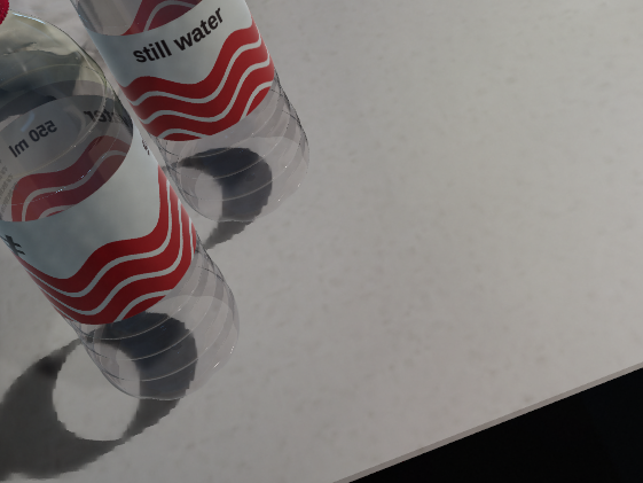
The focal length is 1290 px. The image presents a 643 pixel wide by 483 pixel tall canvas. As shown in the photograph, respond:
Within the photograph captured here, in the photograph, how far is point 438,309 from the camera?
20.56 inches

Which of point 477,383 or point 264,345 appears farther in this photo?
point 264,345

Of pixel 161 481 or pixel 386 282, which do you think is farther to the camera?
pixel 386 282

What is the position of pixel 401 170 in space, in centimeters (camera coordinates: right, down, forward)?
(3.6, -3.2, 58.2)

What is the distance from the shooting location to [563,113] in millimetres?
576

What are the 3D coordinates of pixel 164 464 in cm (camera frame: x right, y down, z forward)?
(-6.2, 8.8, 51.2)

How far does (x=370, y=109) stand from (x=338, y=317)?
0.126m

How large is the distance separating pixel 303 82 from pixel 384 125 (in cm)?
6.1

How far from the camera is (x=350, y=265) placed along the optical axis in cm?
55.3

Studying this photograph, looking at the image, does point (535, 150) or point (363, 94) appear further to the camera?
point (363, 94)

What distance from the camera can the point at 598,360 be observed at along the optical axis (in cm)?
48.2

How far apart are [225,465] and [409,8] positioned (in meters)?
0.273

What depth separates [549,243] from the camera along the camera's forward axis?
52.8cm

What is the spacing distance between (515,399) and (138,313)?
0.477ft

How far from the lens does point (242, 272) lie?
56.9 centimetres

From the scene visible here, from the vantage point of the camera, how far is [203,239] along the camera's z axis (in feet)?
1.940

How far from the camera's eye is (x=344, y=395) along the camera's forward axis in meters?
0.507
